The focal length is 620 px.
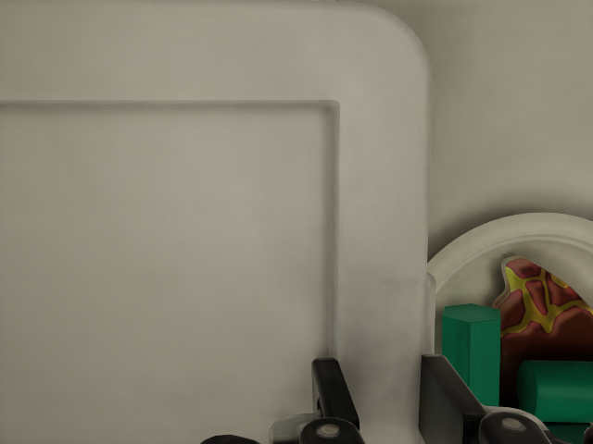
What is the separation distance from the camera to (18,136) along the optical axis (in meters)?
0.151

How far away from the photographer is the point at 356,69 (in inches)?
5.81

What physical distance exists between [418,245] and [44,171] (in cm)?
9.5

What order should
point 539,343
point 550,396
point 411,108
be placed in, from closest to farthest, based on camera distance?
point 411,108 < point 550,396 < point 539,343

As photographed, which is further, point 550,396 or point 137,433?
point 550,396

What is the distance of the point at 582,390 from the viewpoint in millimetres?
293

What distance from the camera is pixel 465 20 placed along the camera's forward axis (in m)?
0.304

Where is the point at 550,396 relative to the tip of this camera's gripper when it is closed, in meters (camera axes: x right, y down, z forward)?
(0.099, 0.037, 0.125)

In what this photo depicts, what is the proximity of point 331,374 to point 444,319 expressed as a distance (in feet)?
0.551

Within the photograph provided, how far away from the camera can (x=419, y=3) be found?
30.2 cm

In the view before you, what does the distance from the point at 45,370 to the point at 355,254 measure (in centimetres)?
8.7

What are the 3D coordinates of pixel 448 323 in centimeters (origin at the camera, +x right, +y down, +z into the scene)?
(7.5, 5.0, 30.5)

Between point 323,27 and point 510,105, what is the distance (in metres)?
0.196

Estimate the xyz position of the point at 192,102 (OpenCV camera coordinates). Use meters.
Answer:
(-0.025, -0.029, 0.148)

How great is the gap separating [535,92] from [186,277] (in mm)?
227

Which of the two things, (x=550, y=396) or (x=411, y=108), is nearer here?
(x=411, y=108)

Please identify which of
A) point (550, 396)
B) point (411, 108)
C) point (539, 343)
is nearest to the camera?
point (411, 108)

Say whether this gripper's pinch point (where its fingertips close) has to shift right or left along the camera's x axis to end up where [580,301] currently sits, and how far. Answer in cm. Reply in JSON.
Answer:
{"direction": "right", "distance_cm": 12.2}

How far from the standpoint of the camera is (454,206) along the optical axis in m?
0.320

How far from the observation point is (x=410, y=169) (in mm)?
152

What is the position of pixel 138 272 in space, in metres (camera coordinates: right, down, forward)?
(-0.041, 0.013, 0.159)

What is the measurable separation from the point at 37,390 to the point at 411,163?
11.4 centimetres

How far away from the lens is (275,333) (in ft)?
0.537

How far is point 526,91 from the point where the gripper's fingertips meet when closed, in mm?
205

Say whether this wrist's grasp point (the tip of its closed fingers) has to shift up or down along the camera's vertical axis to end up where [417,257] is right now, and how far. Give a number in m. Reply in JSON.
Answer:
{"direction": "up", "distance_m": 0.036}

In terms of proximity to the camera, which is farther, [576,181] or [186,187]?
[576,181]

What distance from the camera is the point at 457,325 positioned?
0.302 m
